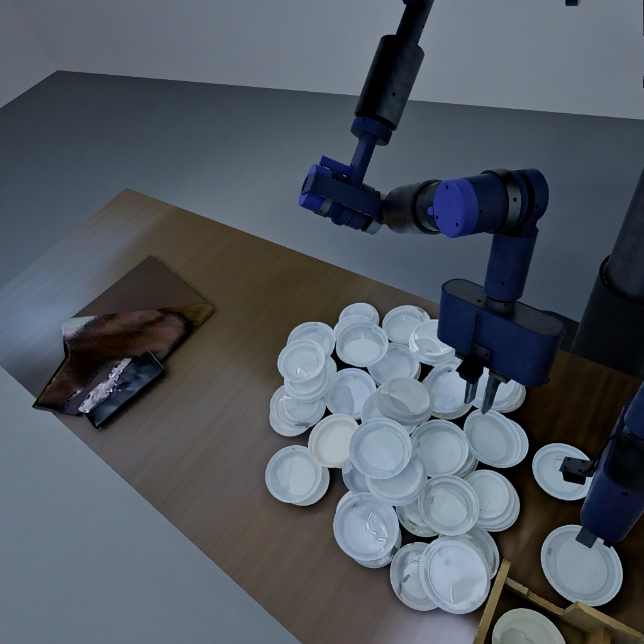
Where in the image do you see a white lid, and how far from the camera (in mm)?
[447,583], 591 mm

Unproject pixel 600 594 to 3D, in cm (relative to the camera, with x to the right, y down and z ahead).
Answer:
(34.7, 33.8, 57.7)

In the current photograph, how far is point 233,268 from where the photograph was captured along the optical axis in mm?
1104

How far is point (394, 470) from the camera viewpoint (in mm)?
658

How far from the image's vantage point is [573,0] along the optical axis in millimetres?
614

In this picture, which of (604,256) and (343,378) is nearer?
(343,378)

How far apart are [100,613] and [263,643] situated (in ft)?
2.096

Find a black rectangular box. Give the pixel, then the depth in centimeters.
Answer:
(129,387), 92.5 centimeters

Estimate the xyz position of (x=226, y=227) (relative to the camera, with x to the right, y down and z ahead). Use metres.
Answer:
(-0.248, -0.246, 1.207)

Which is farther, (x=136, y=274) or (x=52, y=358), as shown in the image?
(x=136, y=274)

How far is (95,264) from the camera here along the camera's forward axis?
123.4 cm

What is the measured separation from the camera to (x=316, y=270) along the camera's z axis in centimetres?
104.1

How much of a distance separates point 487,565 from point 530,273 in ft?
6.115

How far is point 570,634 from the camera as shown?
0.558 meters

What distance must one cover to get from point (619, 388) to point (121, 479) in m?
1.943

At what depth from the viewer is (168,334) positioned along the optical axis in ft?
3.290

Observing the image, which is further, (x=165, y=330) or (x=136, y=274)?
(x=136, y=274)

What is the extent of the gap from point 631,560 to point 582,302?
1681mm

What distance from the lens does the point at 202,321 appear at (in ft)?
3.333
